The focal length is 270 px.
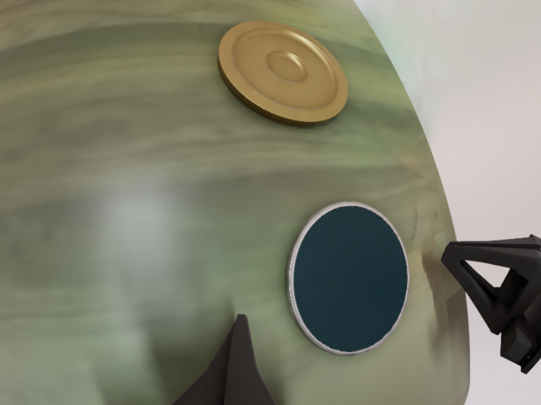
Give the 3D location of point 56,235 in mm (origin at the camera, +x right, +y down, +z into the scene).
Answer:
(-116, 17, 111)

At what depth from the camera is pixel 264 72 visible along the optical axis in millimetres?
182

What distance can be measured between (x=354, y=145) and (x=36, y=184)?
0.22 meters

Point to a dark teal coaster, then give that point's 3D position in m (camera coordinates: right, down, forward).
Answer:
(329,300), at (0.037, 0.060, 0.153)

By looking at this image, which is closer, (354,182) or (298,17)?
(354,182)

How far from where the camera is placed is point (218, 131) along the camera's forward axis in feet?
0.53

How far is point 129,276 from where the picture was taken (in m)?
0.12

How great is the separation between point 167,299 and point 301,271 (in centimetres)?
7.7

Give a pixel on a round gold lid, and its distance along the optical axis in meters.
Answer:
(304, 97), 0.188 meters

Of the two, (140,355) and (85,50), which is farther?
(85,50)

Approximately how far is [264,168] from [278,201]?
0.02m

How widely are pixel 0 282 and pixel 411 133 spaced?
1.151ft

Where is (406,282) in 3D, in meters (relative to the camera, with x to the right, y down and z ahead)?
(0.104, 0.061, 0.180)

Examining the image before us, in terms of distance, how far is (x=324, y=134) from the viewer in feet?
0.63

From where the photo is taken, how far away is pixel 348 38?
0.818 ft

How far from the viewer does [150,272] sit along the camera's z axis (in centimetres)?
12.6

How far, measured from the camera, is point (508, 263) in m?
0.13

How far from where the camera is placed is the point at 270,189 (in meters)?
0.16

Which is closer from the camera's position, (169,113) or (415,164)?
(169,113)
